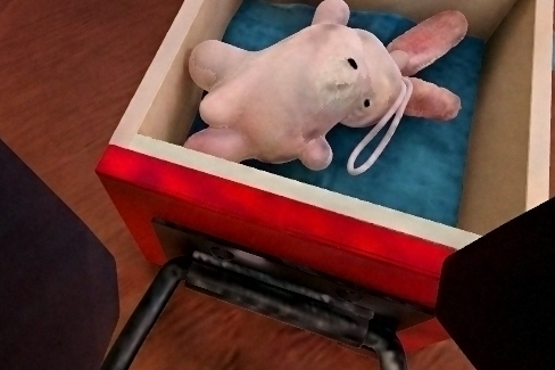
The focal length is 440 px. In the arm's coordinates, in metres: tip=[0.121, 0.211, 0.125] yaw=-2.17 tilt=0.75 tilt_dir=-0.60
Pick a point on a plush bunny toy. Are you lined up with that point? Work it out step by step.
Plush bunny toy: pixel (241, 100)
Where the gripper would land if it went straight down: (248, 347)
Offset right in the picture ≈ -0.005 m
Offset up in the picture ≈ 0.063 m
Picture right, in the arm's axes = (cos(yaw), sin(yaw)) = (cos(-2.17), sin(-2.17)) = (-0.564, -0.826)
Picture up, in the arm's axes = (-sin(yaw), cos(yaw)) = (0.826, -0.564)
Move = offset right · picture right + offset up · picture up = -0.005 · (-0.564, -0.826) + 0.063 · (0.826, -0.564) = (0.055, -0.031) m
Goal = tip + move = (0.121, 0.211) + (0.055, -0.031) = (0.176, 0.180) m
Distance to move = √(0.055² + (-0.031)²) = 0.063 m
Lined up (within 0.02 m)? 0.063 ≥ 0.02, so no
